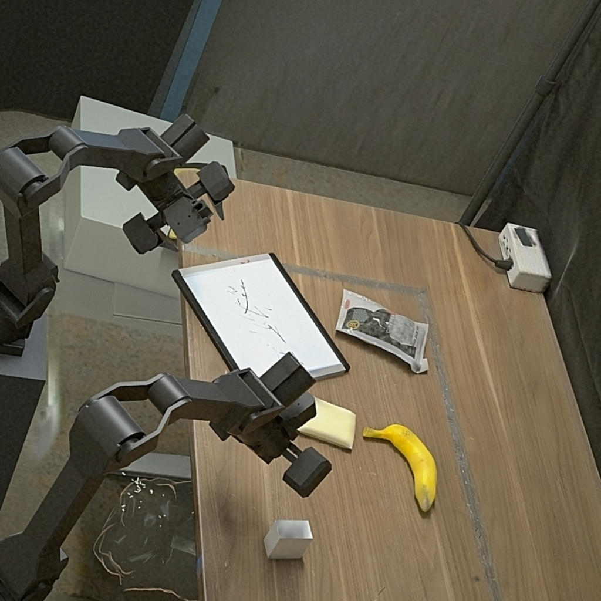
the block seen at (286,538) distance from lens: 2.0 metres
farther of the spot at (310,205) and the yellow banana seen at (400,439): The spot at (310,205)
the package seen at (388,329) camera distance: 2.4 metres
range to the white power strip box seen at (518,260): 2.7 metres
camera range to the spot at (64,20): 3.7 metres
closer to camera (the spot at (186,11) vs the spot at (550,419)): The spot at (550,419)
